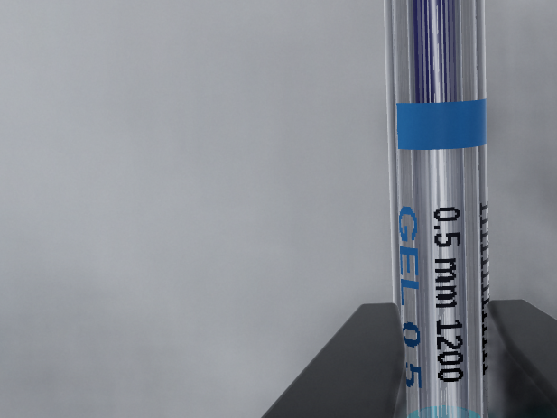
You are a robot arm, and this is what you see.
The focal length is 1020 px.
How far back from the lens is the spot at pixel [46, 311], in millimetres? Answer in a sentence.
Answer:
The spot at pixel [46, 311] lies at roughly 145 mm from the camera.
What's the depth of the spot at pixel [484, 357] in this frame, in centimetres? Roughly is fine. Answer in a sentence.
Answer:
The estimated depth of the spot at pixel [484, 357] from the camera is 10 cm.
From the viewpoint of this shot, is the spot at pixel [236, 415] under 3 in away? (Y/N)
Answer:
N
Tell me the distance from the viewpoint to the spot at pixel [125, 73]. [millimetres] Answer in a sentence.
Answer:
The spot at pixel [125, 73] sits 139 mm from the camera.
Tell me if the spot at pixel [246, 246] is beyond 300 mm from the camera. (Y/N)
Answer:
N
